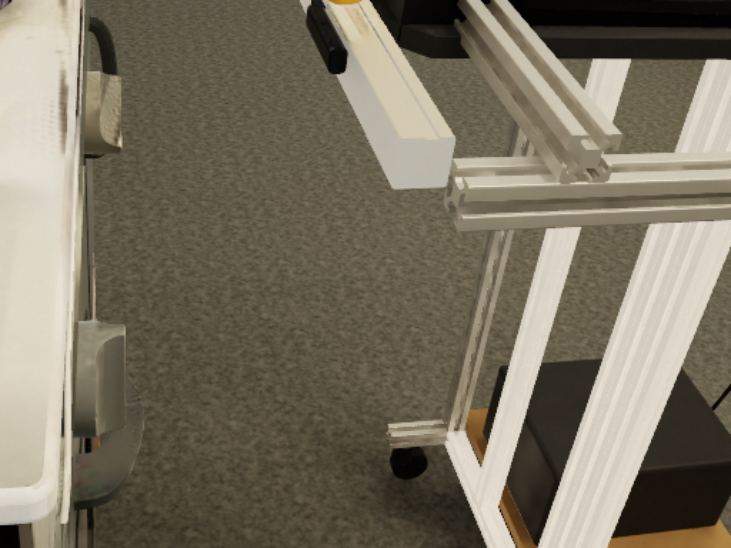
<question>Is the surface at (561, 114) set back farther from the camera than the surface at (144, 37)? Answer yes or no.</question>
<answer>No</answer>
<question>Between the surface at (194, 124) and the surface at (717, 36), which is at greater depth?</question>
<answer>The surface at (194, 124)</answer>
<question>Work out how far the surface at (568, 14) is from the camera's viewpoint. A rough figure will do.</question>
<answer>0.47 m</answer>
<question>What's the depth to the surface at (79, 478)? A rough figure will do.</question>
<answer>0.41 m</answer>
